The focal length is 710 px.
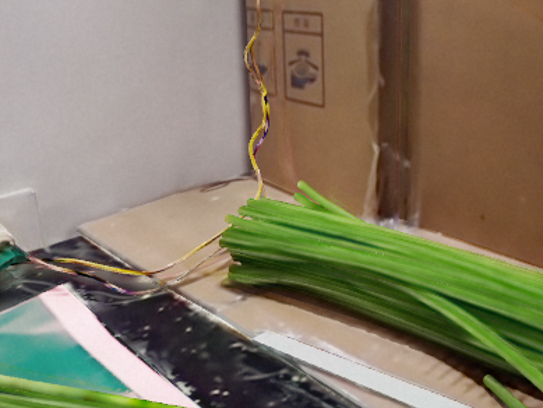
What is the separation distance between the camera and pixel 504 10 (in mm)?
432

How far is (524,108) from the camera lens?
44.1 centimetres

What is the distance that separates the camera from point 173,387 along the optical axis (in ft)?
1.27

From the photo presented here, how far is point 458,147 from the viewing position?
0.49m

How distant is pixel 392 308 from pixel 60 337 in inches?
7.68

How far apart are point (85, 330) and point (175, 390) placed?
8.9cm

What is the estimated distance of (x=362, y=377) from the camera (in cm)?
37.2

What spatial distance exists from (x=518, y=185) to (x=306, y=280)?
0.15 m

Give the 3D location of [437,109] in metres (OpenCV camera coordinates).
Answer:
(0.119, -0.067, 0.497)

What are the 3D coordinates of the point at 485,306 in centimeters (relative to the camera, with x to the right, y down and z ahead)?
(10.9, 5.2, 36.0)

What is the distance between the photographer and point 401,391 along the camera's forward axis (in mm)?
358

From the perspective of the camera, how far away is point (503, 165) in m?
0.47

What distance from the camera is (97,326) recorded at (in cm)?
45.1

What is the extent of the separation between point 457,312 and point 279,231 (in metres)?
0.13
